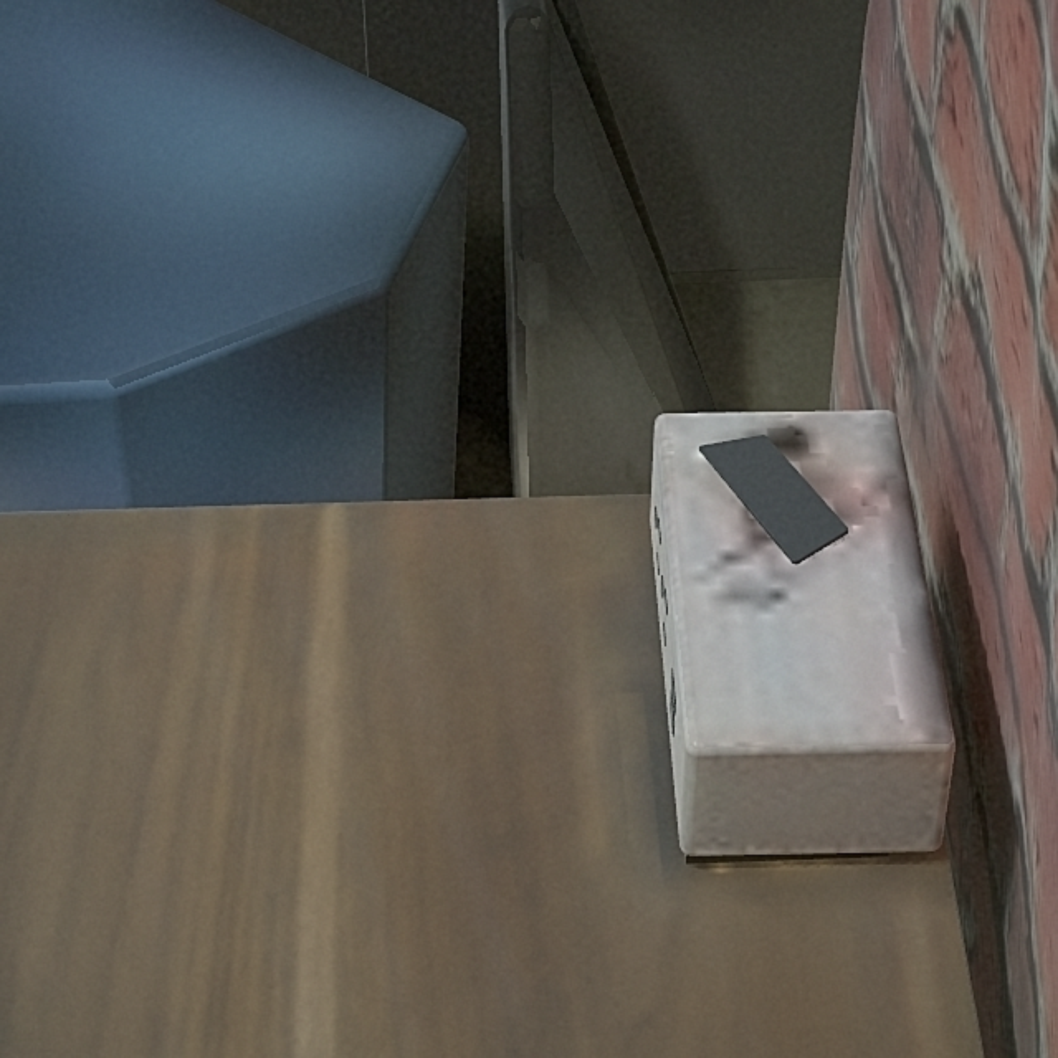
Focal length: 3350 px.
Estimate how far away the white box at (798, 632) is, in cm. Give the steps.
Actual size ~ 7.6 cm
Endpoints: (661, 645), (933, 620)
Apparent size = sqrt((933 - 661)**2 + (645 - 620)**2) = 273 px
Distance = focal length * actual size / apparent size = 3350 * 7.6 / 273 = 93.3 cm
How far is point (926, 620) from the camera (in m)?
0.919
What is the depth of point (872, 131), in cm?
113.0
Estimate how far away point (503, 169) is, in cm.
217.1
